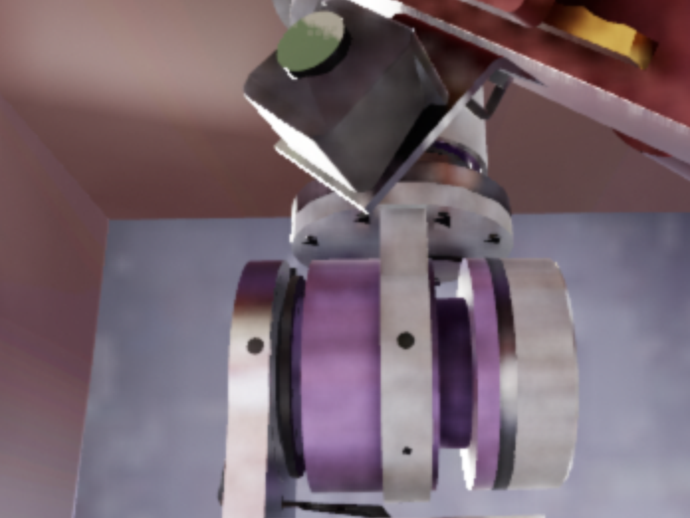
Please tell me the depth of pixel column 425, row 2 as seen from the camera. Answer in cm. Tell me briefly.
Maybe 12.8cm.
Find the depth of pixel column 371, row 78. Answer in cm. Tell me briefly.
12.0cm.
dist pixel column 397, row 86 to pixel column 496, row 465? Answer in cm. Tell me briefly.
Roughly 27.5cm in a straight line.
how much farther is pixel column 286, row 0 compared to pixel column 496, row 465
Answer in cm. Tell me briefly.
Just about 14.5cm.
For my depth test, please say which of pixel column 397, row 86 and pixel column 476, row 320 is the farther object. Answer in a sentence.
Pixel column 476, row 320 is farther.
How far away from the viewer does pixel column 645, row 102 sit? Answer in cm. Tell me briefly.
10.0cm or so.
